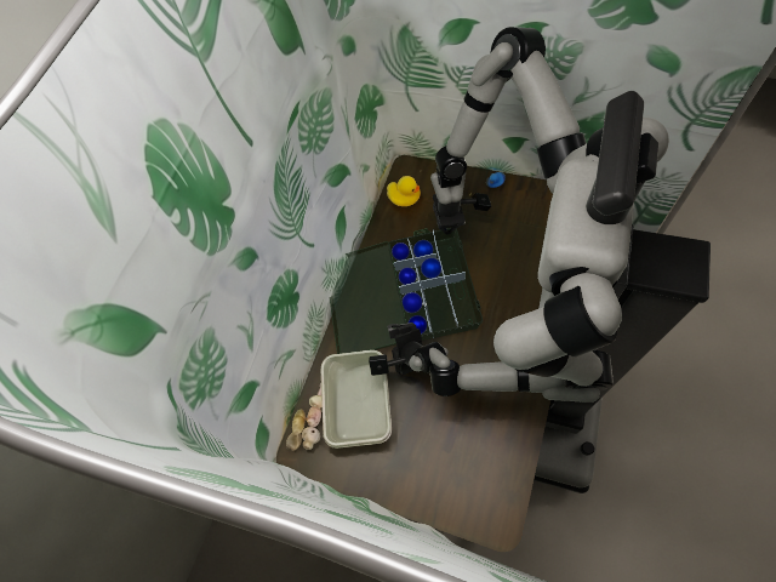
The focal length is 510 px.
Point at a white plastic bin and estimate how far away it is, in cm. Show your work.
Location: (341, 381)
Endpoints: (350, 352), (358, 446)
Span in pixels = √((358 - 350)² + (446 - 352)²) = 94 px
Real span ≈ 22.8 cm
Depth = focal length · real span / span in pixels = 510 · 22.8 / 94 = 123.7 cm
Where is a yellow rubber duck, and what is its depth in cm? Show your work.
Location: (406, 188)
Endpoints: (390, 199), (418, 185)
Span in pixels = √((418 - 390)² + (199 - 185)²) = 31 px
Real span ≈ 9.1 cm
Depth = focal length · real span / span in pixels = 510 · 9.1 / 31 = 149.7 cm
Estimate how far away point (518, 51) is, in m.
0.95
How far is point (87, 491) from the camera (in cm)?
126.0
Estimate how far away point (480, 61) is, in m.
1.03
